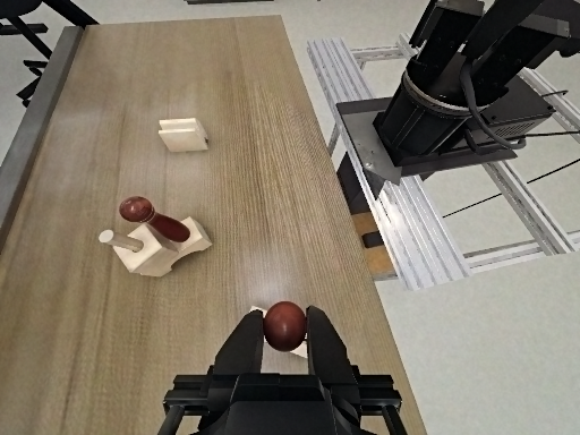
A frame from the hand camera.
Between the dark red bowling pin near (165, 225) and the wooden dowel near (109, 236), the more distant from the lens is the dark red bowling pin.
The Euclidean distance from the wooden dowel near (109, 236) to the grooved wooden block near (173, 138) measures 168 mm.
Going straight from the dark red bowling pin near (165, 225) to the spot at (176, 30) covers 473 mm.
